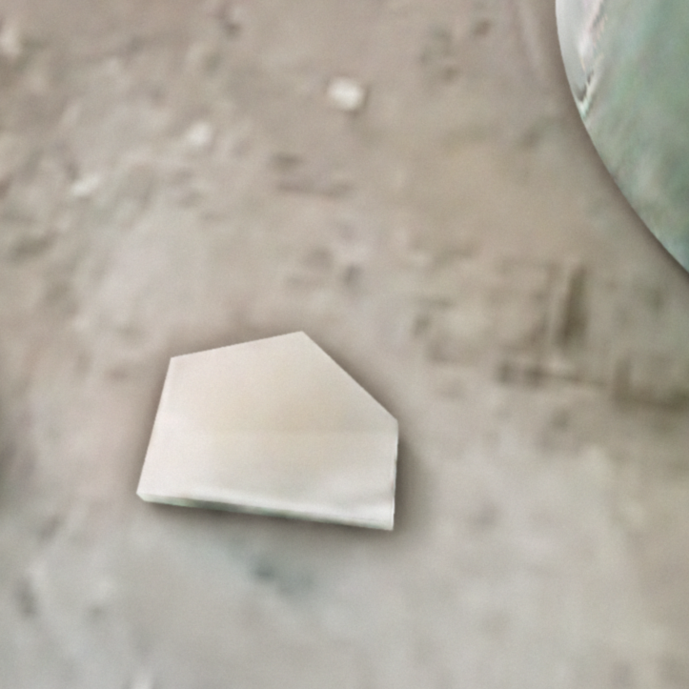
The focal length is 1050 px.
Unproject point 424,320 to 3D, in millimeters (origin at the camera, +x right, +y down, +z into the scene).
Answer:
(20, -6, 260)

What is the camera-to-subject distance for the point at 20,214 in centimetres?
27.9

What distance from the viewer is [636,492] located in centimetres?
24.1

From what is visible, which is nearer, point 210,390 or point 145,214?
point 210,390

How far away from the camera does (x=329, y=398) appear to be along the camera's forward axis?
245 millimetres

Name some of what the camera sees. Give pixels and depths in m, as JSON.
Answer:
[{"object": "five-sided shard", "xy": [273, 431], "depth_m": 0.243}]

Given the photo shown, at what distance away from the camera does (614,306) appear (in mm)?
258

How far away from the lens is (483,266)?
0.27 meters

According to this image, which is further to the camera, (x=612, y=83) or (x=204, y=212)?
(x=204, y=212)

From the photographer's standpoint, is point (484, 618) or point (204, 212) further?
point (204, 212)

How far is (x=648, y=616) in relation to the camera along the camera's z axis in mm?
231

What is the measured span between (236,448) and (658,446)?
98mm

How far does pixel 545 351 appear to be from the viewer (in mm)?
255

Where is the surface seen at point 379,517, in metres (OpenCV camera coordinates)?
(0.008, 0.038, 0.234)

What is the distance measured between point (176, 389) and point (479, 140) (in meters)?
0.10

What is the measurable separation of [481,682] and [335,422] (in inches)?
2.56

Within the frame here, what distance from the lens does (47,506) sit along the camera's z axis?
250mm

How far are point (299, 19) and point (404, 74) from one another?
0.04 metres
